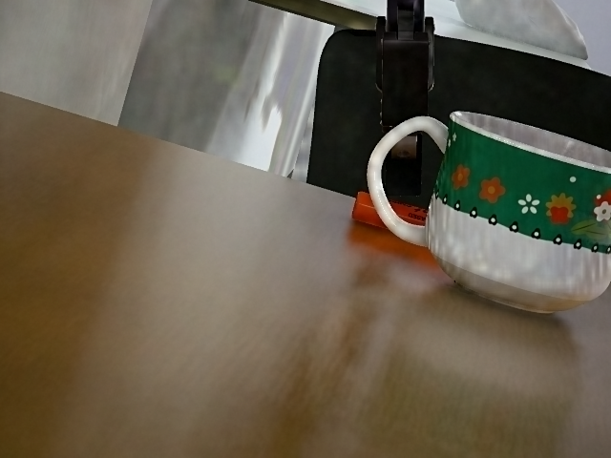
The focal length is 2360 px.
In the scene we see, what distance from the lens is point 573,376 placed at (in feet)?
3.859

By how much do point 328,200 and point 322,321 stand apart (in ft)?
1.257

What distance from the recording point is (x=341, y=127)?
2183mm

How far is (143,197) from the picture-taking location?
52.22 inches

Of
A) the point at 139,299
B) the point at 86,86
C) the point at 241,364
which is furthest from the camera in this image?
the point at 86,86

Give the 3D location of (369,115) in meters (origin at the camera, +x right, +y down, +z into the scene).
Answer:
(0.059, -0.104, 2.177)

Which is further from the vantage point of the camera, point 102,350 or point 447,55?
point 447,55

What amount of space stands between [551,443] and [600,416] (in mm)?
89

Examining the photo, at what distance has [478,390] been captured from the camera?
1079 millimetres

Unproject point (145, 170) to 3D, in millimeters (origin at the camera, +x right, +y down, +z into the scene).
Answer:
(-96, -35, 1419)

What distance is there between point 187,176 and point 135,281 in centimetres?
34.9

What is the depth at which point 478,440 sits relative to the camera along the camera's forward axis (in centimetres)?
98.4

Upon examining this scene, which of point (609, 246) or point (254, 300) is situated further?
point (609, 246)

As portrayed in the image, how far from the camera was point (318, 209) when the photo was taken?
1.463 meters

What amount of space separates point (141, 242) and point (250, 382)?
23.9 cm

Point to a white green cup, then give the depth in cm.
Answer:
(491, 220), 128.7 cm

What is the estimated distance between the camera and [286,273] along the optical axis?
4.021 ft

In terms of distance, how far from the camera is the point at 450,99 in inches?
84.86
